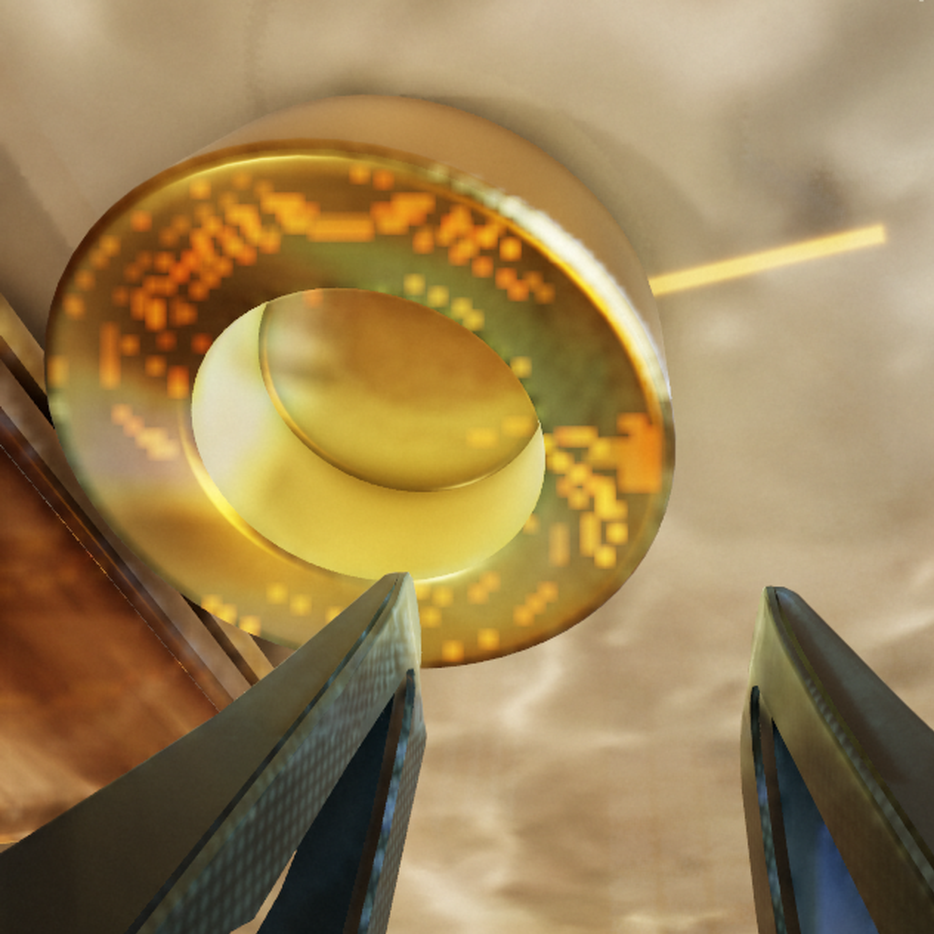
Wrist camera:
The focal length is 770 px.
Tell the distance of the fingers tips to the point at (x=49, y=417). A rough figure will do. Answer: 11 cm
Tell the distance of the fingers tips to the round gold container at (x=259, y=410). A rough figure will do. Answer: 8 cm
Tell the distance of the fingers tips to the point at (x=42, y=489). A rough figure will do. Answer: 11 cm
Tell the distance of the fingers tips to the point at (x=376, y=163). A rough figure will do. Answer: 6 cm
